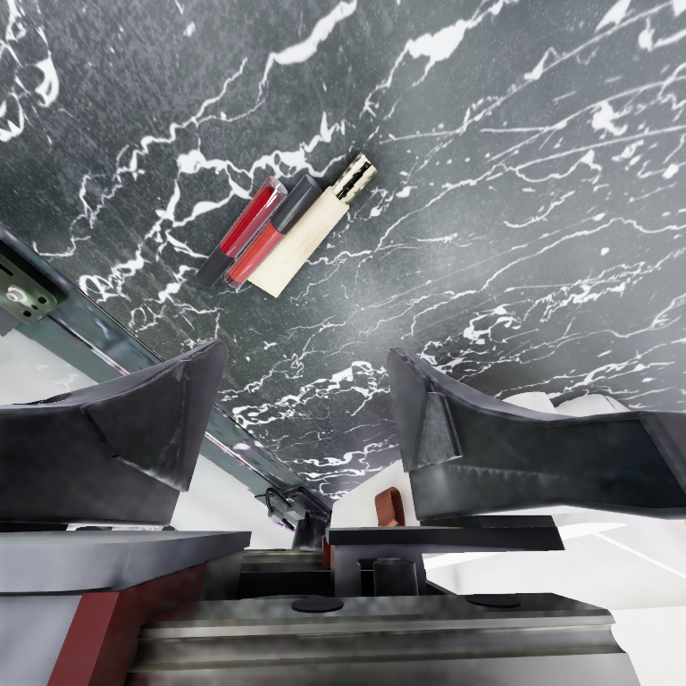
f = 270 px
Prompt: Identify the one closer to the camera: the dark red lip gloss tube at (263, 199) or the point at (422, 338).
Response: dark red lip gloss tube at (263, 199)

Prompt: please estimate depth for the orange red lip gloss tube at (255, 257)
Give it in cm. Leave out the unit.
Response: 20.7

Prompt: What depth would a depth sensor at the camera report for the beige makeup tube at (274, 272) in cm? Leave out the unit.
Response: 21.8

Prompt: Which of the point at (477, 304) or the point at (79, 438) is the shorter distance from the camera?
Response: point at (79, 438)

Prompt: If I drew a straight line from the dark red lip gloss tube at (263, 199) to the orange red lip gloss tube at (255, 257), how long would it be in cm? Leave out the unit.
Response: 4.2

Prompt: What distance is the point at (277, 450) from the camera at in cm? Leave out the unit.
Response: 40.8

